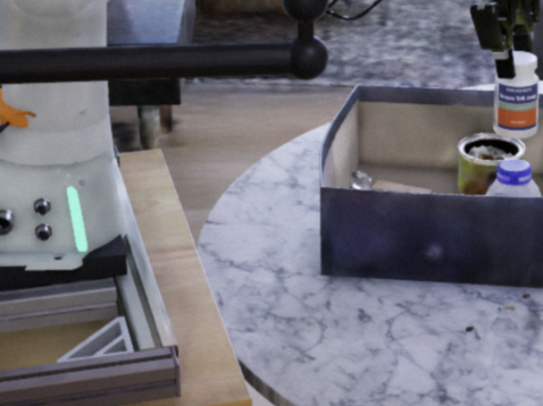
What's the camera's distance to the pill bottle seen at (508, 106)? Answer in a sentence.
Answer: The camera sees the pill bottle seen at (508, 106) at a depth of 2.19m.
How wide does the hand have to open to take the pill bottle seen at (508, 106)? Answer in a sentence.
Answer: To fit around the pill bottle seen at (508, 106), the fingers should spread 0.05m.
Need the pill bottle seen at (508, 106)'s length. Answer in a sentence.
Answer: The object referred to as the pill bottle seen at (508, 106) is roughly 0.08m long.
